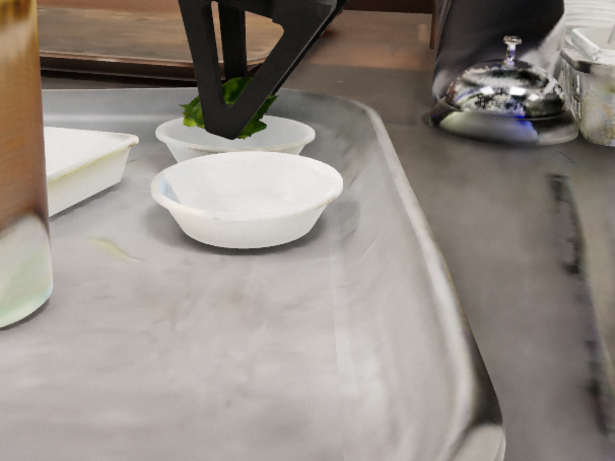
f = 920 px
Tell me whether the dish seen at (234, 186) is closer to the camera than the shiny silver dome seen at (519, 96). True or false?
True
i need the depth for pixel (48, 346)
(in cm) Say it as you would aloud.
Twenty-six centimetres
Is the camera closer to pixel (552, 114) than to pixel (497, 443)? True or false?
False
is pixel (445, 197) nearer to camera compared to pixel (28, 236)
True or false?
False
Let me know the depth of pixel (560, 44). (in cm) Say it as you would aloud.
Fifty-five centimetres
